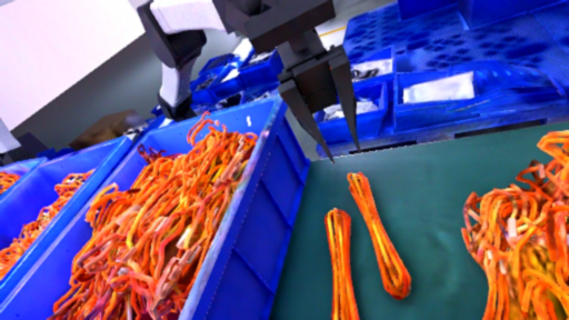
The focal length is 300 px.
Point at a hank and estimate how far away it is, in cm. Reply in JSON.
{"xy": [167, 295], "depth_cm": 26.8}
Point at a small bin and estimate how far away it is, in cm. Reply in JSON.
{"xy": [421, 107], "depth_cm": 130.6}
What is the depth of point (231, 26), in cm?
42.2
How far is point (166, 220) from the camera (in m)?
0.330
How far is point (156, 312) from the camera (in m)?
0.259
